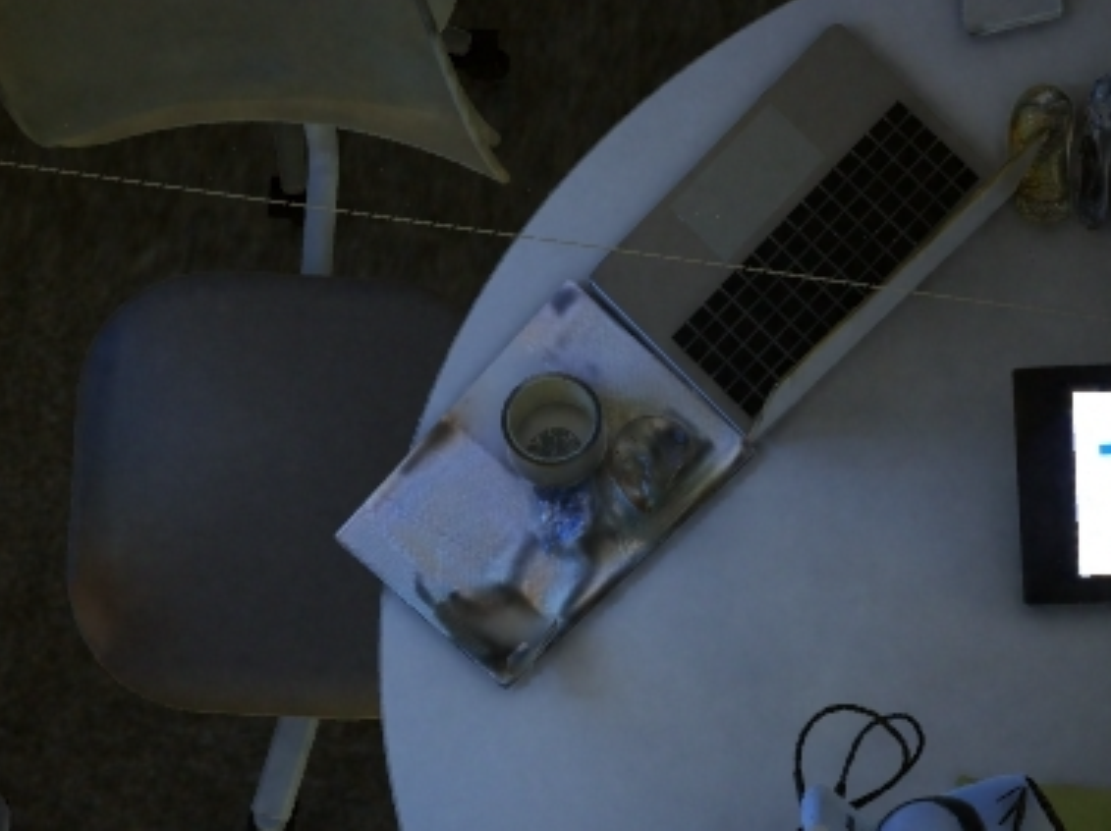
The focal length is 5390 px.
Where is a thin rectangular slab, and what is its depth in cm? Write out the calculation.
Location: (520, 534)
Edges: (427, 619), (662, 365)
Apparent size = sqrt((662 - 427)^2 + (619 - 365)^2) = 346 px
True size ≈ 29.7 cm
Depth = focal length * true size / apparent size = 5390 * 29.7 / 346 = 462.7 cm
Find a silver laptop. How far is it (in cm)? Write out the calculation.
Location: (891, 160)
Edges: (666, 364), (924, 106)
Apparent size = sqrt((924 - 666)^2 + (364 - 106)^2) = 365 px
True size ≈ 32.0 cm
Depth = focal length * true size / apparent size = 5390 * 32.0 / 365 = 472.5 cm
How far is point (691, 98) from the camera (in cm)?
464.2
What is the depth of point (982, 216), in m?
4.521
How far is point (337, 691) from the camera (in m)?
4.752
